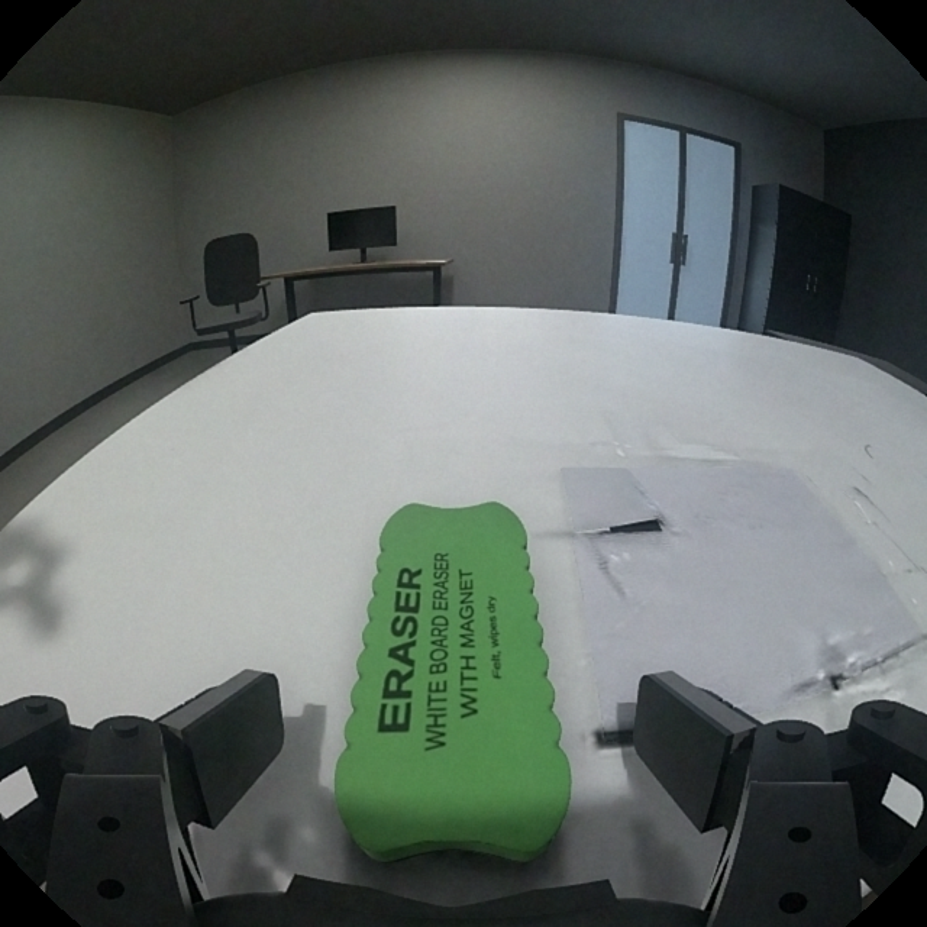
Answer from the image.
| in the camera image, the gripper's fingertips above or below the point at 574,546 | below |
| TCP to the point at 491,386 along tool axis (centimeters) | 22.9 |
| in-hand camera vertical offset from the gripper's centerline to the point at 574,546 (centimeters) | up: 3.6 |
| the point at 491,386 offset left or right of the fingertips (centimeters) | right: 2.5 |
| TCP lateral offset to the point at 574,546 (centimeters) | right: 4.8 |
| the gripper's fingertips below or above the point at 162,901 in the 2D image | above |
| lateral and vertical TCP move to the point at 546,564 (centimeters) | right: 3.4 and up: 3.0 |
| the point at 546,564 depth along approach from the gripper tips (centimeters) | 6.8 |
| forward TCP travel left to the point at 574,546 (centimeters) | 7.6 |
